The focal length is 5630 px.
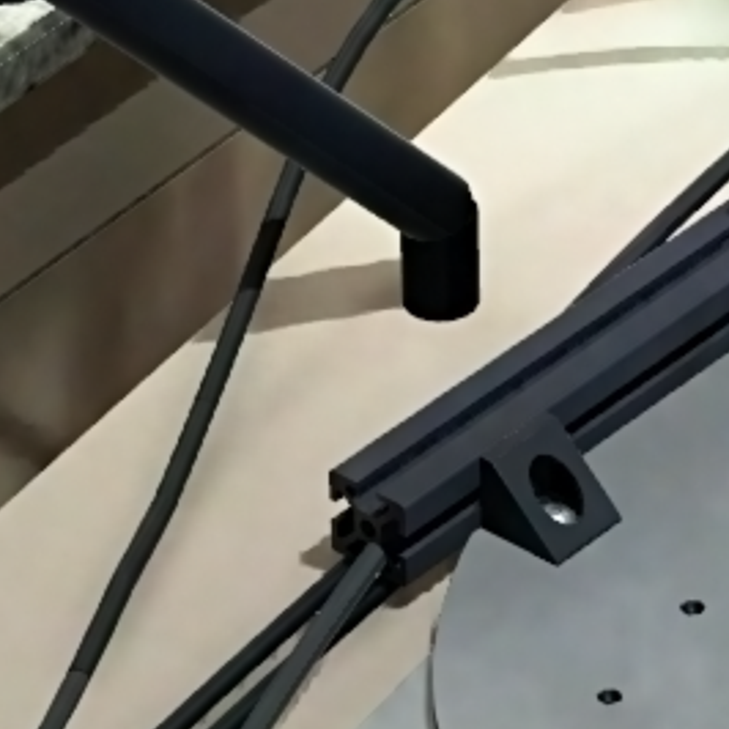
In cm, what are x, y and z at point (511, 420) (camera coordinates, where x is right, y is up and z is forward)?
(3.6, -1.4, 139.8)

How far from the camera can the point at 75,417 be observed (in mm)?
1735

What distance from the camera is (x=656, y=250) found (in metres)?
1.46

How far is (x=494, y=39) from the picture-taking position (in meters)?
1.86

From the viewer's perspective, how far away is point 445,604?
1.37 m

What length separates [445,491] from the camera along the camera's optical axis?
1381 mm

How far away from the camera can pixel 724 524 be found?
1.40 m

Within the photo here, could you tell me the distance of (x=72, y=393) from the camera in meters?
1.73

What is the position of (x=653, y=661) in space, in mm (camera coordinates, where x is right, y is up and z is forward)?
(69, -71, 1354)

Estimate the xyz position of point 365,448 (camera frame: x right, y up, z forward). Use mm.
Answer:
(0, -21, 1390)

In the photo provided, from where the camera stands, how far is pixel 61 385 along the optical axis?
1.72m

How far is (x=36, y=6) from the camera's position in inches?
63.52
